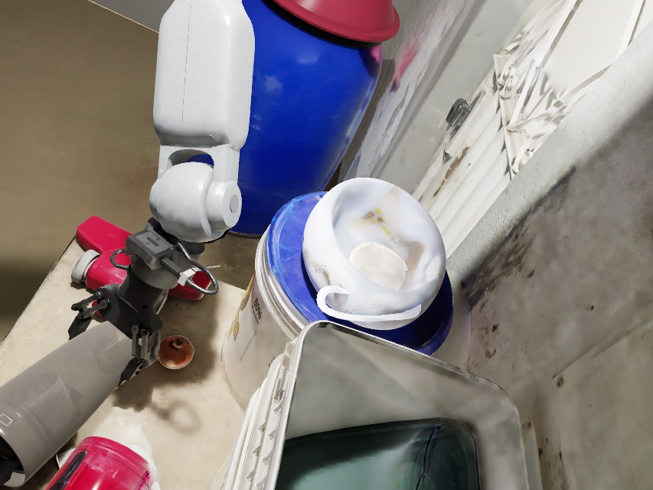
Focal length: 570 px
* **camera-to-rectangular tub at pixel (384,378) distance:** 23 inches
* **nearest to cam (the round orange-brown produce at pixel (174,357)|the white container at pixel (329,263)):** the white container
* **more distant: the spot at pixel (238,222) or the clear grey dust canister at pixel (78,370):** the spot at pixel (238,222)
